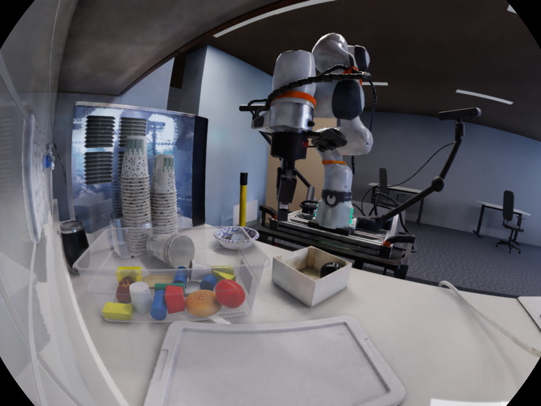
**Question:** For this image, determine the depth of the surface at [282, 285].
**Answer:** 458 mm

**Question:** quick q: the wooden box near [302, 284] farther from cam than the surface at [258, 347]? Yes or no?
**Answer:** yes

**Question:** Distance of the clear plastic bin near [167, 247] from the lens?
**Answer:** 444 mm

**Question:** Let me know the depth of the white power cable near [452, 286].
**Answer:** 385 mm

**Question:** Compare the depth of the surface at [359, 337] and the surface at [211, 20]. Which is farther?
**Answer:** the surface at [211, 20]

